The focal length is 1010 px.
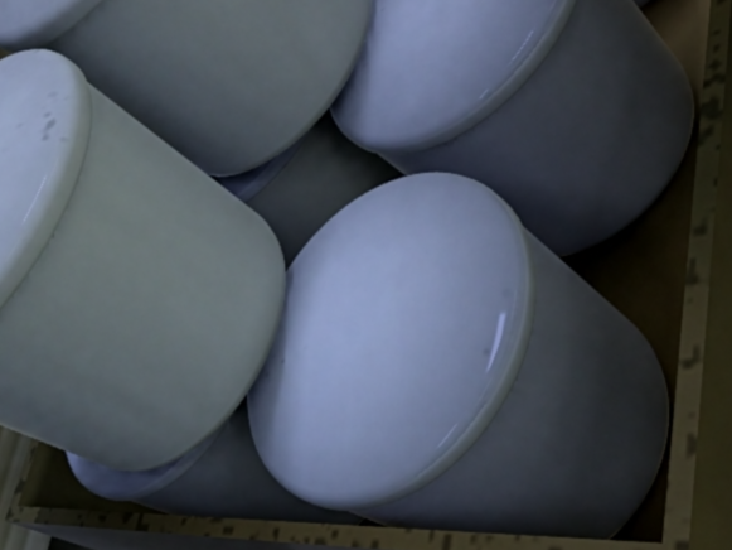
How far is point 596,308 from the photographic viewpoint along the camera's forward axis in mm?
267

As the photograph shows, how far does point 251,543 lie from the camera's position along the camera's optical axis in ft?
0.845

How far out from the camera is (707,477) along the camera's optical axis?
0.187 m

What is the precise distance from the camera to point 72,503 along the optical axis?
34.8 centimetres

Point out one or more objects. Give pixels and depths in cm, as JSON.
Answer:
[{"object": "white tub", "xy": [114, 355], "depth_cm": 24.4}]

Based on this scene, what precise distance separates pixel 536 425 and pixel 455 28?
114 millimetres

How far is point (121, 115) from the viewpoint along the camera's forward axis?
25.6 centimetres

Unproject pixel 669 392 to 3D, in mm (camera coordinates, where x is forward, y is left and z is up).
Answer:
(288, -87, -34)

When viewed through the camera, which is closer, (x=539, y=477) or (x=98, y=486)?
(x=539, y=477)

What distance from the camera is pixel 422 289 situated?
24.4cm

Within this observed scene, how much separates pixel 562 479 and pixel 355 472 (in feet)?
0.177

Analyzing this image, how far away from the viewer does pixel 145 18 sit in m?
0.268

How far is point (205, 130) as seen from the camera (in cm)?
30.2

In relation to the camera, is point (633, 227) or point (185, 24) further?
point (633, 227)

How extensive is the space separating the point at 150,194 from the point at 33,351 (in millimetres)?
46

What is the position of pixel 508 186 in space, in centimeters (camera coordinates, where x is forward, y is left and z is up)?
(30.1, -4.2, 2.6)

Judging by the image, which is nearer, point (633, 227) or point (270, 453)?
point (270, 453)

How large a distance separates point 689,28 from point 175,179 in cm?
19.0
